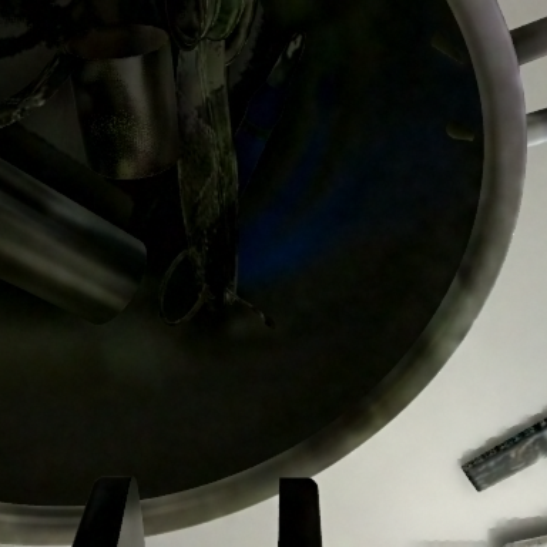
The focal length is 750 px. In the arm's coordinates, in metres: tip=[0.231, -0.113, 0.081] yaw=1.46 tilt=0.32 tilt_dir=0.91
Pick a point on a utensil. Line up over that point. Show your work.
Utensil: at (215, 248)
Where the gripper would land: (117, 154)
Error right in the image ≈ 0.024 m
Error up in the image ≈ -0.018 m
Image right, in the arm's axes = (cos(yaw), sin(yaw)) = (cos(1.46), sin(1.46)) = (0.111, 0.994)
Image up, in the arm's axes = (-sin(yaw), cos(yaw)) = (-0.994, 0.111)
Move = error right * image right + error up * image up = 0.024 * (0.111, 0.994) + (-0.018) * (-0.994, 0.111) = (0.021, 0.022) m
Target = tip + move = (0.231, -0.113) + (0.021, 0.022) = (0.252, -0.091) m
Distance to move = sqrt(0.021^2 + 0.022^2) = 0.030 m
Lined up before the move (within 0.02 m)? 0.030 >= 0.02, so no
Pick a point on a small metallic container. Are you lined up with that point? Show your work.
Small metallic container: at (116, 136)
Where the gripper would land: (117, 154)
Error right in the image ≈ -0.001 m
Error up in the image ≈ 0.021 m
Image right, in the arm's axes = (cos(yaw), sin(yaw)) = (cos(1.46), sin(1.46)) = (0.111, 0.994)
Image up, in the arm's axes = (-sin(yaw), cos(yaw)) = (-0.994, 0.111)
Move = error right * image right + error up * image up = -0.001 * (0.111, 0.994) + 0.021 * (-0.994, 0.111) = (-0.021, 0.001) m
Target = tip + move = (0.231, -0.113) + (-0.021, 0.001) = (0.210, -0.112) m
Distance to move = sqrt((-0.021)^2 + 0.001^2) = 0.021 m
Lined up (within 0.02 m)? 0.021 >= 0.02, so no
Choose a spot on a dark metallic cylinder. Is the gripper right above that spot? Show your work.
Dark metallic cylinder: at (4, 212)
Where the gripper would land: (117, 154)
Error right in the image ≈ -0.036 m
Error up in the image ≈ 0.002 m
Image right, in the arm's axes = (cos(yaw), sin(yaw)) = (cos(1.46), sin(1.46)) = (0.111, 0.994)
Image up, in the arm's axes = (-sin(yaw), cos(yaw)) = (-0.994, 0.111)
Move = error right * image right + error up * image up = -0.036 * (0.111, 0.994) + 0.002 * (-0.994, 0.111) = (-0.006, -0.036) m
Target = tip + move = (0.231, -0.113) + (-0.006, -0.036) = (0.225, -0.149) m
Distance to move = sqrt((-0.006)^2 + (-0.036)^2) = 0.036 m
Lined up (within 0.02 m)? 0.036 >= 0.02, so no
